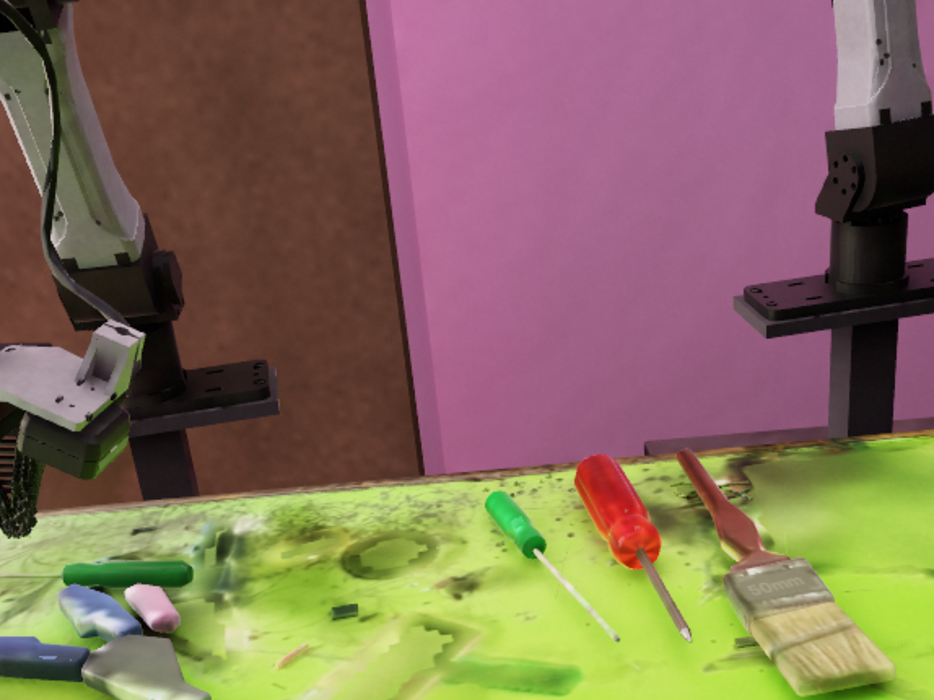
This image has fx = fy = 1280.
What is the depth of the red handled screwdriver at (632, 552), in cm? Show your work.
Physical span: about 2.8 cm
Endpoints: (618, 561), (660, 537)
Apparent span = sqrt((660 - 618)^2 + (561 - 537)^2) = 48 px
Distance = focal length * physical span / apparent span = 1280 * 2.8 / 48 = 74.7 cm
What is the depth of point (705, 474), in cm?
80.7
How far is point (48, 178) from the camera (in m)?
0.697
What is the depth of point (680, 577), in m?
0.737
